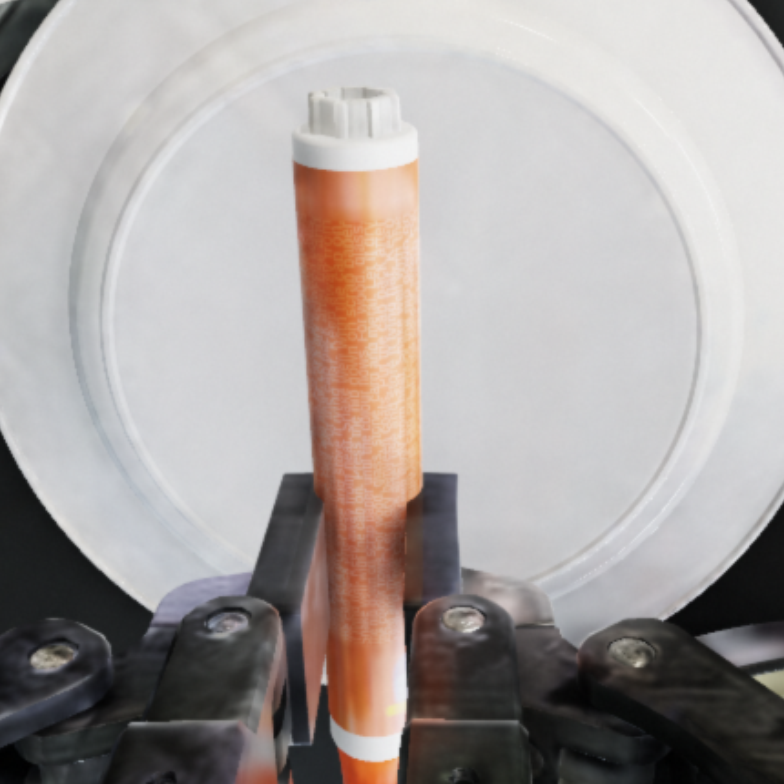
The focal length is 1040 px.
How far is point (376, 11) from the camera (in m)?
0.193
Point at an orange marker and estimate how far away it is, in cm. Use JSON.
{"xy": [365, 505], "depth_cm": 14.8}
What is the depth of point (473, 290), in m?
0.214
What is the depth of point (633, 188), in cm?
20.5
